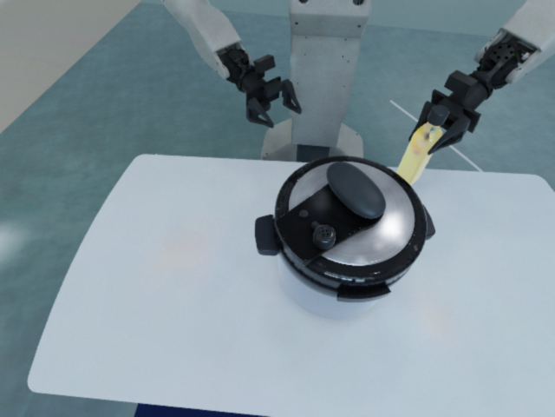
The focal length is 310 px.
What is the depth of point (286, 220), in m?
0.478
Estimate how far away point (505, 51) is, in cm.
58.0
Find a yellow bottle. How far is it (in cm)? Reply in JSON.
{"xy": [428, 133], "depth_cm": 59.7}
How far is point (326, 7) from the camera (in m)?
0.681
